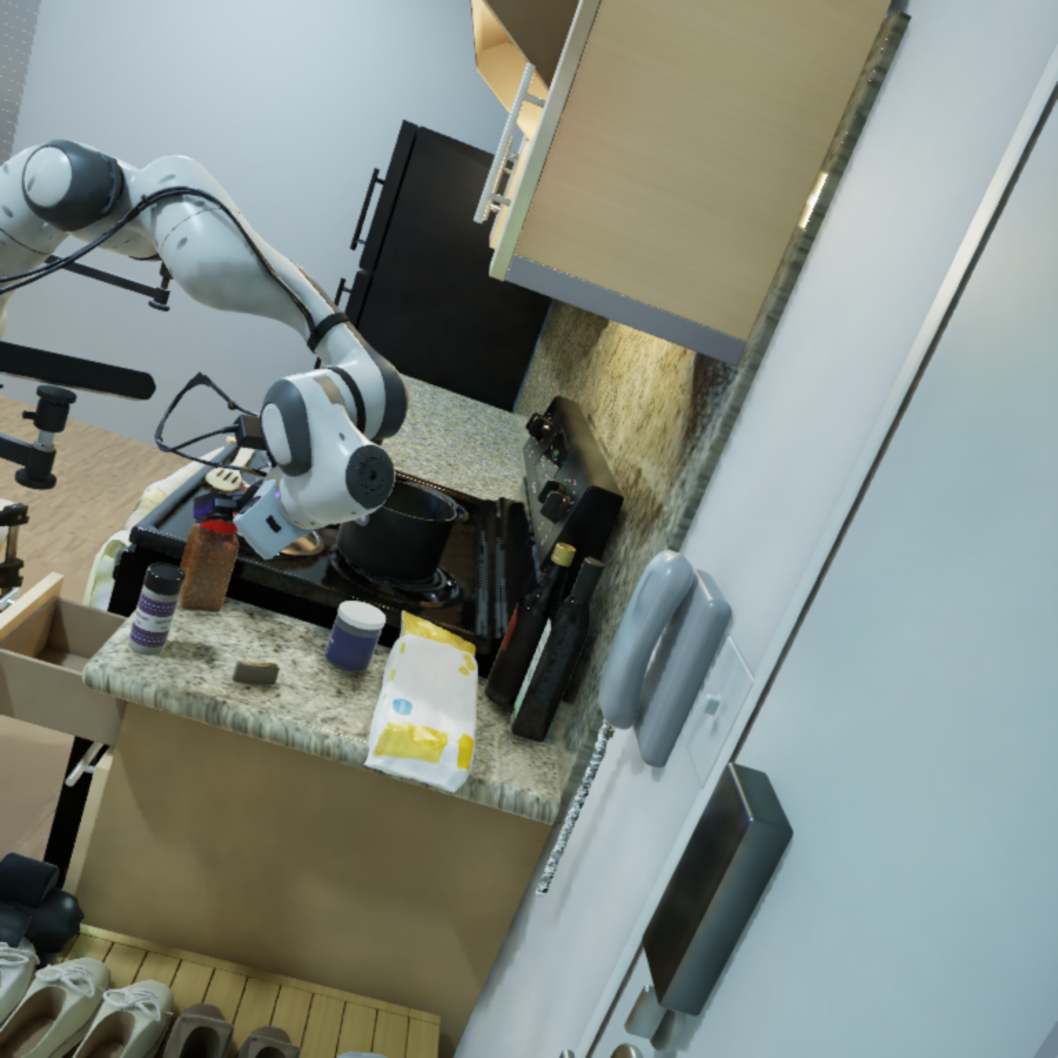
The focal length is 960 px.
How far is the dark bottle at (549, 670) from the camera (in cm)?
137.9
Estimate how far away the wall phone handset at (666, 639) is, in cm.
100.4
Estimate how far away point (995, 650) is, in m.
0.515
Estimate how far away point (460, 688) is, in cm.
130.3
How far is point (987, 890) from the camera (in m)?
0.463
